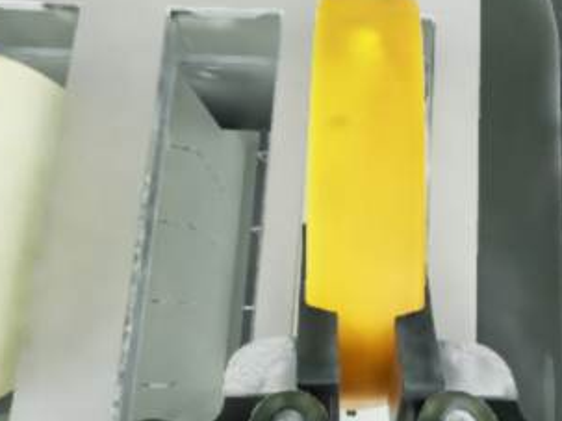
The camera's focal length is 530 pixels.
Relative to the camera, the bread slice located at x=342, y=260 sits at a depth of 3.6 inches.
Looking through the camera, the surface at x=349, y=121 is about 3.7 inches away.
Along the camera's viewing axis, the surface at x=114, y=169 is 6.5 inches out.
